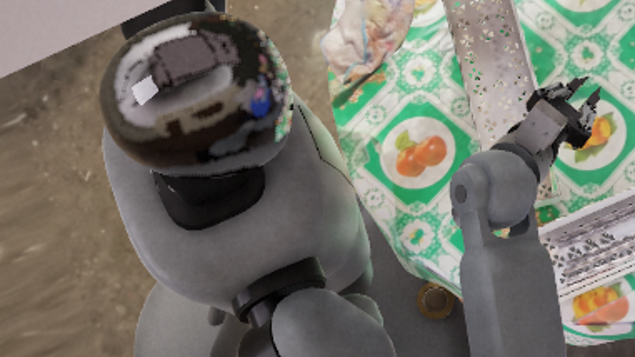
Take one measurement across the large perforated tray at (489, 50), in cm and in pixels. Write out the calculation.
Real span ≈ 10.0 cm
Edges: (455, 53), (523, 35)
Apparent span = sqrt((523 - 455)^2 + (53 - 35)^2) = 70 px
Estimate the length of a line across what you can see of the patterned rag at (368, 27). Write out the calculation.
Real span ≈ 11.1 cm
Edges: (342, 15), (403, 44)
Apparent span = sqrt((403 - 342)^2 + (44 - 15)^2) = 68 px
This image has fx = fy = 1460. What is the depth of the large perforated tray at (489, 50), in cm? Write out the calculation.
Depth = focal length * real span / apparent span = 1460 * 10.0 / 70 = 208.6 cm
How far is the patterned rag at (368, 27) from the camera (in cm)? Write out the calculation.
Depth = focal length * real span / apparent span = 1460 * 11.1 / 68 = 238.3 cm
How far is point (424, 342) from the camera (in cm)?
241.1
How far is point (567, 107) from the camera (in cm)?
188.9
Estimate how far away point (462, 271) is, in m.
1.70
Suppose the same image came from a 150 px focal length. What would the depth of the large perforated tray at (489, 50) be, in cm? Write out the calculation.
Depth = focal length * real span / apparent span = 150 * 10.0 / 70 = 21.4 cm
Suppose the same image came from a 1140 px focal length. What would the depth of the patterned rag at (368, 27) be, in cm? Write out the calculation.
Depth = focal length * real span / apparent span = 1140 * 11.1 / 68 = 186.1 cm
